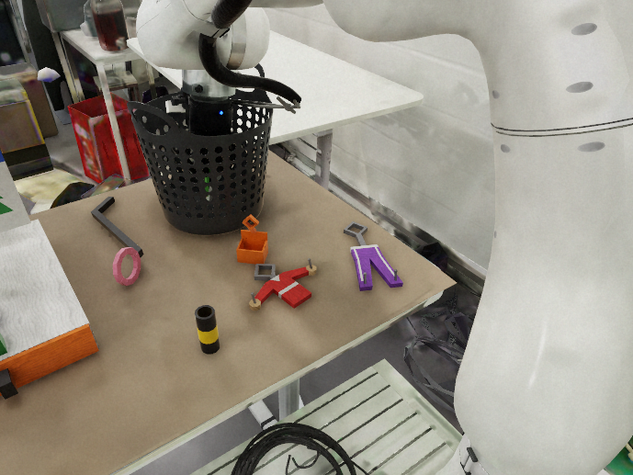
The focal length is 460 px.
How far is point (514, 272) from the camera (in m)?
0.319
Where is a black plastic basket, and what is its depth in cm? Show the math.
Location: (206, 215)
Opposite edges: (144, 158), (266, 171)
Size in the image = sqrt((266 - 144)^2 + (171 - 158)^2) = 123 px
Physical size: about 21.3 cm
Depth = focal length * physical size / size in the image = 460 * 21.3 / 123 = 79.7 cm
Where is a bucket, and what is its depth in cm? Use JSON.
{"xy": [254, 252], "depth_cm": 77.1}
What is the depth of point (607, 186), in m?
0.272
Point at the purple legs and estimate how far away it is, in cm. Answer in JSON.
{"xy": [364, 254], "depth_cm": 79.0}
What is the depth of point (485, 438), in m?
0.320
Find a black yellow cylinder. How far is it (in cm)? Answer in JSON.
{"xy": [208, 342], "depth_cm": 62.1}
